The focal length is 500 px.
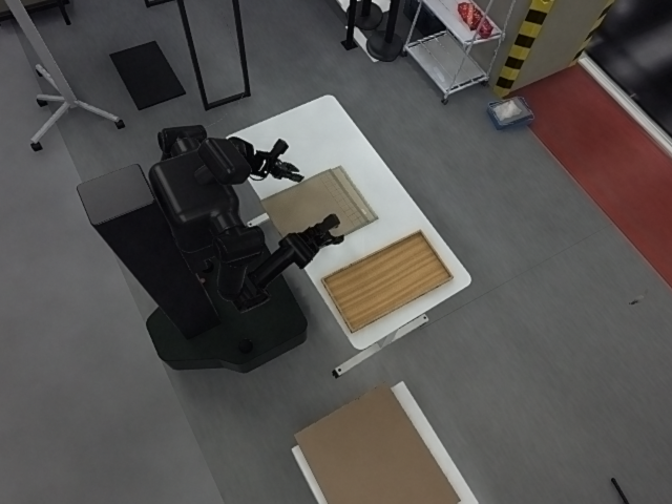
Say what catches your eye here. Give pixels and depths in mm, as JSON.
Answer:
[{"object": "snack bag", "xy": [475, 15], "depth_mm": 3266}, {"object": "white box", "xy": [457, 481], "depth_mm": 2063}, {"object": "container", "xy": [516, 119], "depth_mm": 3440}, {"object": "post", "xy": [389, 53], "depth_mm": 3741}, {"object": "wooden tray", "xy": [411, 273], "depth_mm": 2095}, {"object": "rack", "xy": [447, 75], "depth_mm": 3609}]

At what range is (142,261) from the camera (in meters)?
1.64

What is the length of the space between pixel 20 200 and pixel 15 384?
3.651ft

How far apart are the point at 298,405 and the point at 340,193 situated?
114.6cm

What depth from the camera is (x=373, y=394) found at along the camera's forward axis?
2.19 meters

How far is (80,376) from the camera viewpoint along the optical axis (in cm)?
261.4

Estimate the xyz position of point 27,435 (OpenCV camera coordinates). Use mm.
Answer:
(-1488, 887, 2481)

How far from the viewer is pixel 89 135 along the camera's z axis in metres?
3.28

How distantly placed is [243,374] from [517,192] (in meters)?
2.10

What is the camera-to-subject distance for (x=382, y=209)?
87.91 inches

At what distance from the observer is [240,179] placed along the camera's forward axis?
1.52m

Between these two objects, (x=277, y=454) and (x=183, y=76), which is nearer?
(x=277, y=454)

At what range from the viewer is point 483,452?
2544 millimetres

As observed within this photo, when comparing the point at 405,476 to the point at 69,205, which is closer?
the point at 405,476

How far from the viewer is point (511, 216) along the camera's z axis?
10.480ft

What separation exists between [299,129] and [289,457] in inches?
63.76

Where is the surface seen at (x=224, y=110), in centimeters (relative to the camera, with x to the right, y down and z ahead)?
(-76.3, -96.8, 343.8)

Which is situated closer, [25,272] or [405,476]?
[405,476]
